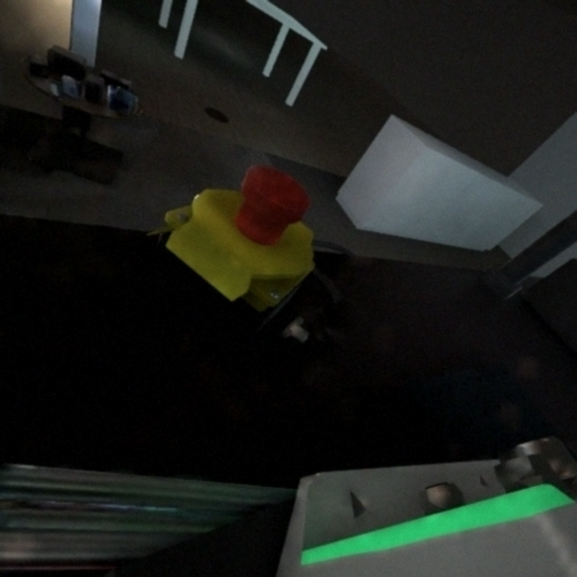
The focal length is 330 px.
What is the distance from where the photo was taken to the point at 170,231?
206 millimetres

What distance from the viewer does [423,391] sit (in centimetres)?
24.4

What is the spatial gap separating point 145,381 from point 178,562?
8.9 centimetres

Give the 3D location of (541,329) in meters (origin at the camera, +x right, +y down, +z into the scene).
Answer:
(0.373, 0.061, 0.486)

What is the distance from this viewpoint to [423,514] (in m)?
0.131

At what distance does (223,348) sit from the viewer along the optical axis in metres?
0.201

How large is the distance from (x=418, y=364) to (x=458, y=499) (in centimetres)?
19.0

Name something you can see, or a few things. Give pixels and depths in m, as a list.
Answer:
- stop button (204, 254): 0.176 m

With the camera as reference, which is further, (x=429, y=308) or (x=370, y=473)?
(x=429, y=308)

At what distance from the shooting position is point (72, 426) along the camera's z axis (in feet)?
0.458

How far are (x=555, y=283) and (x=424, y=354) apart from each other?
35.1cm

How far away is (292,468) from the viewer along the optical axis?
16.0 centimetres

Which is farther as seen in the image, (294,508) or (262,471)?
(262,471)

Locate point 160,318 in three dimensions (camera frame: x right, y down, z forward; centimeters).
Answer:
(-7.5, 1.8, 19.4)

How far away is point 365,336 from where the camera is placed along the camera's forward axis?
0.903 ft

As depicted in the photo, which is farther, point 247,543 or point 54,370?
point 54,370

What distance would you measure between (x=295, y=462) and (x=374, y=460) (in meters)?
0.051

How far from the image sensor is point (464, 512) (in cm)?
6.8
